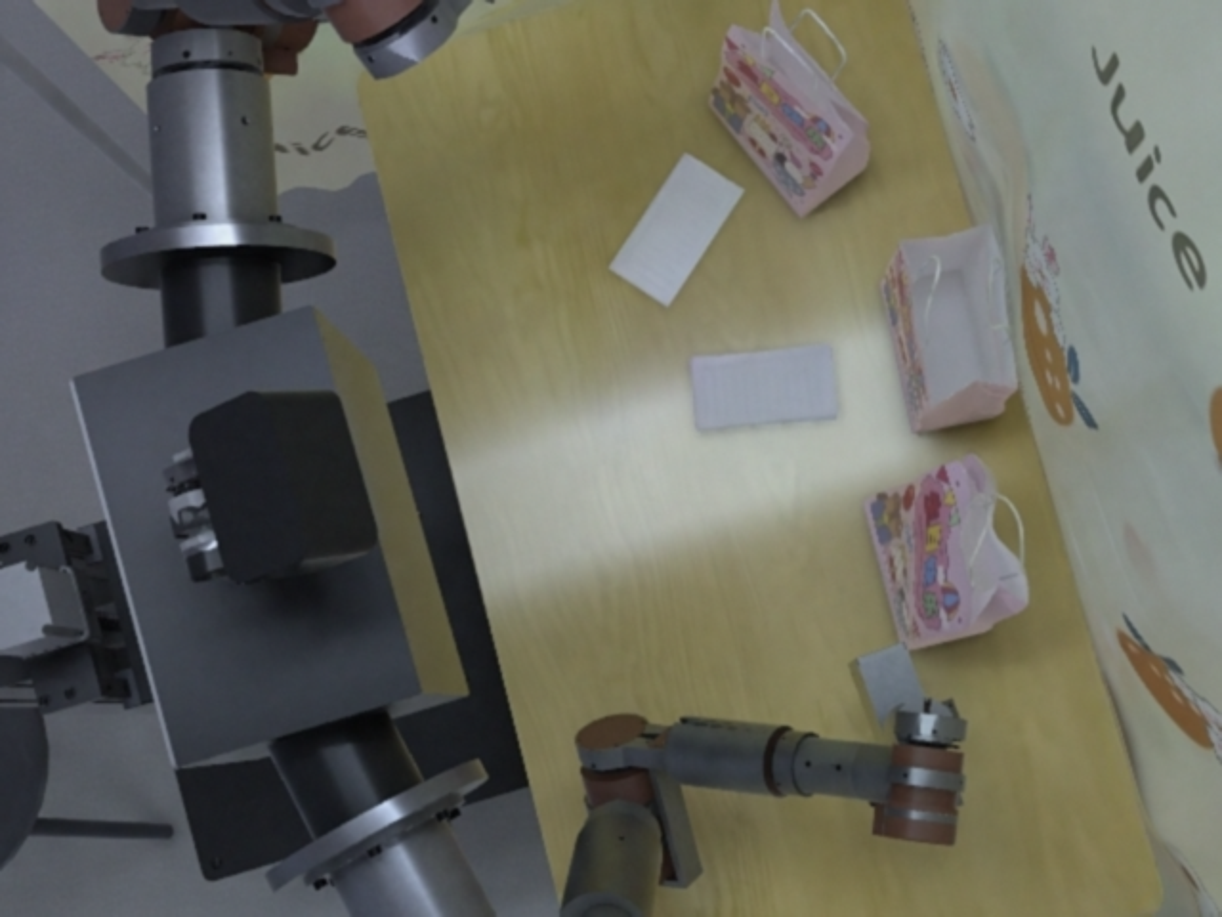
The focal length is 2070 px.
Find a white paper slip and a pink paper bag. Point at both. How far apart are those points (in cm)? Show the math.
White paper slip: pixel (732, 405), depth ≈ 200.0 cm
Pink paper bag: pixel (946, 327), depth ≈ 200.1 cm
Gap across the image ≈ 22.1 cm
Depth gap = 200.1 − 200.0 = 0.1 cm
Distance = √(gap across the image² + depth gap²) = √(22.1² + 0.1²) = 22.1 cm
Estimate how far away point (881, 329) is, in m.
2.01
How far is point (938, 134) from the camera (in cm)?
202.6
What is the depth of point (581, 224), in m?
2.03
